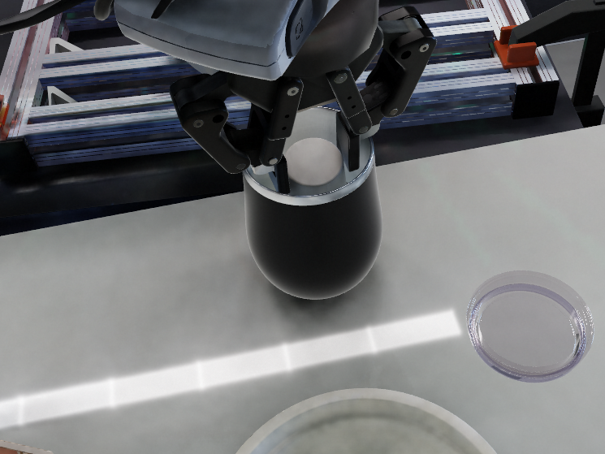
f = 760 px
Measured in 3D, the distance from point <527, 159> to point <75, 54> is 42.8 centimetres.
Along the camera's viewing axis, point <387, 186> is 57.7 centimetres out.
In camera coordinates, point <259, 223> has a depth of 45.8 centimetres.
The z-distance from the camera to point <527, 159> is 58.5 centimetres.
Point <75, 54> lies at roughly 72.8 centimetres from the camera.
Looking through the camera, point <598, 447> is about 43.1 centimetres away.
